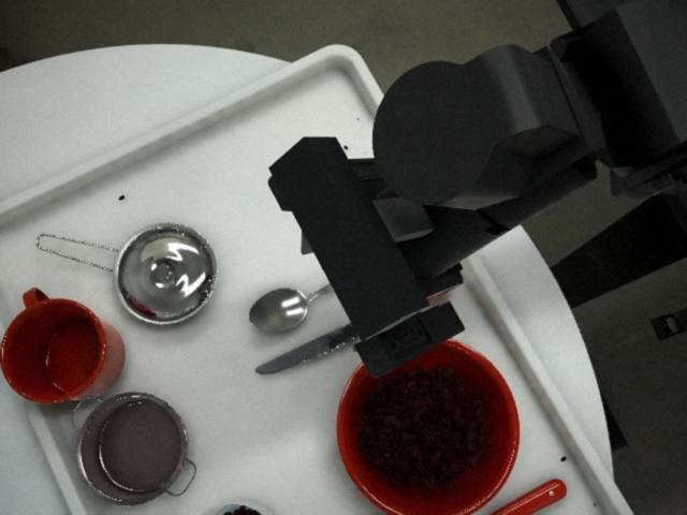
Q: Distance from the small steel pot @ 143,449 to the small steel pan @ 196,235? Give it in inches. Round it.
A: It comes to 8 inches.
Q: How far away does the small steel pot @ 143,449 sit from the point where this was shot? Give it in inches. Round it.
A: Roughly 26 inches from the viewpoint.
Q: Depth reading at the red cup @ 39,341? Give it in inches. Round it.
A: 26 inches from the camera.
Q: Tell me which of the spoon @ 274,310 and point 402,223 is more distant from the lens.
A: The spoon @ 274,310 is the farther one.
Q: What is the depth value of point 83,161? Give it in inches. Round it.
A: Somewhere near 29 inches.
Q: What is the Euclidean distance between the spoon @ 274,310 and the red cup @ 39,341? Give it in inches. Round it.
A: 9 inches
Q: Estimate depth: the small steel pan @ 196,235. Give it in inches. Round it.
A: The camera is 27 inches from the small steel pan @ 196,235.
